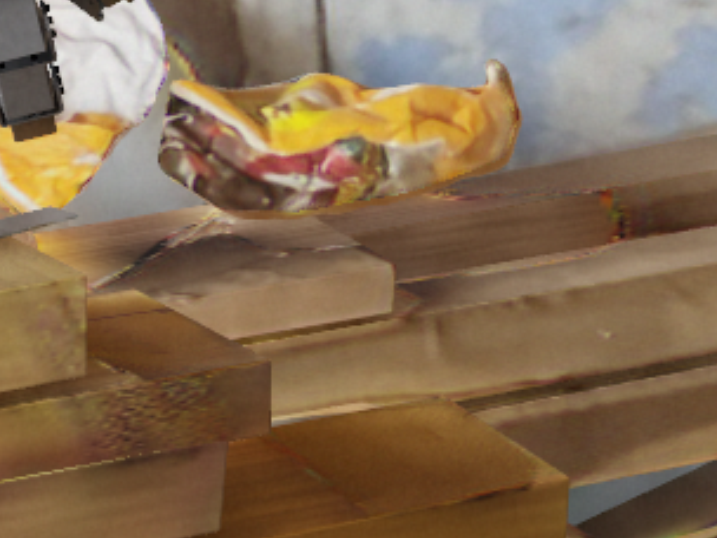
(1) The crumpled packet at pixel (x=267, y=133) is how far from the camera (meters)?
Solution: About 3.87 m from the camera.
(2) the depth at the point at (x=652, y=442) (meters)?
Solution: Around 4.07 m.
(3) At what distance from the camera does the point at (x=387, y=473) appear (meters)?
Solution: About 2.93 m.
(4) camera to the point at (x=359, y=362) longer than camera to the point at (x=43, y=449)? Return a boolean.
Solution: true
(5) Of the point at (x=364, y=281) and the point at (x=31, y=494), which one is farther from the camera?
Solution: The farther one is the point at (x=364, y=281).
(6) How far is the point at (x=222, y=215) from where the picture was taken (meters)?
Solution: Maybe 4.04 m.
